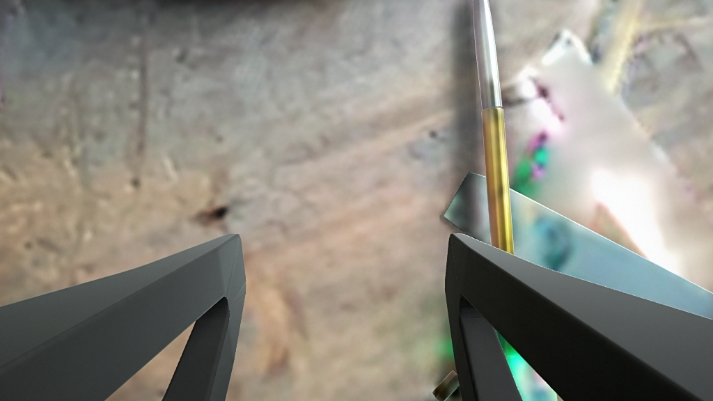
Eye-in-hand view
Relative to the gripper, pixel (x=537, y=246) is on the right.
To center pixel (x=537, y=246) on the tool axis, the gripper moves 67 mm right and 35 mm down.
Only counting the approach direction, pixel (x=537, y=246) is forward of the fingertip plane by 61 mm.
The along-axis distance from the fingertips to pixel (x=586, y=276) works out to 57 mm.
